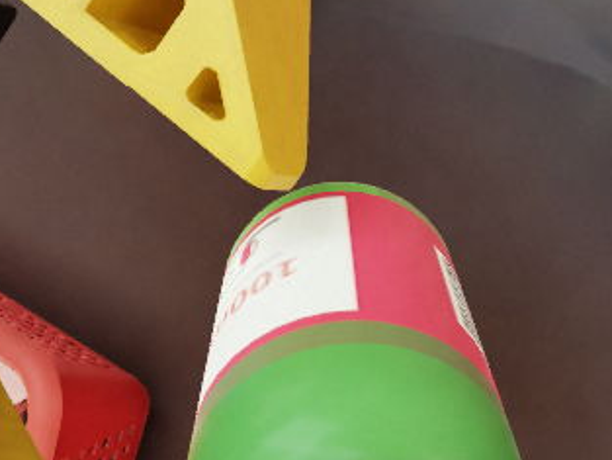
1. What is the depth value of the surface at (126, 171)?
38.7 cm
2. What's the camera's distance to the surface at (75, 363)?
34.5 cm
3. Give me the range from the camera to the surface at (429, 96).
29.9 cm
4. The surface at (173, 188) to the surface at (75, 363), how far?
7.8 cm
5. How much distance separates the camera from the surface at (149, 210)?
37.7 cm
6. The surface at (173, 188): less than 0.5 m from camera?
Yes
